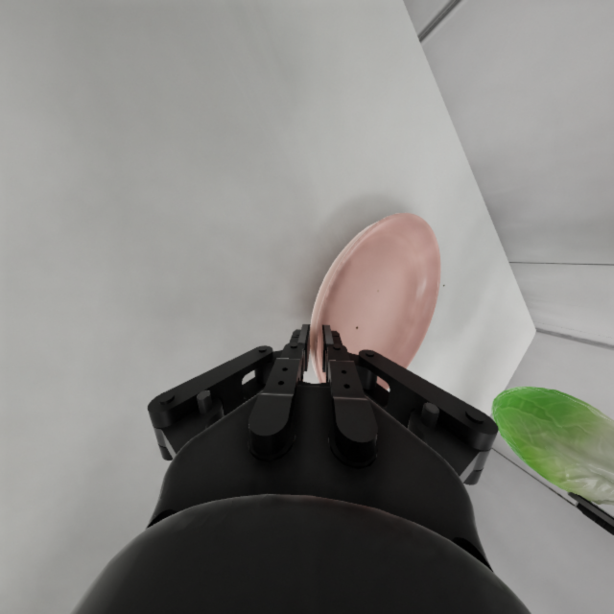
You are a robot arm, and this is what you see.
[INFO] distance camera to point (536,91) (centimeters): 16.1
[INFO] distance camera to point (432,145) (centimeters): 20.0
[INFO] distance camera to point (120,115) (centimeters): 9.8
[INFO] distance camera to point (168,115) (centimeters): 10.6
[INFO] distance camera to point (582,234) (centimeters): 25.4
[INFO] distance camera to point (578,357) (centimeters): 52.7
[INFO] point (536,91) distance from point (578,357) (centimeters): 77.6
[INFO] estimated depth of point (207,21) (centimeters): 10.4
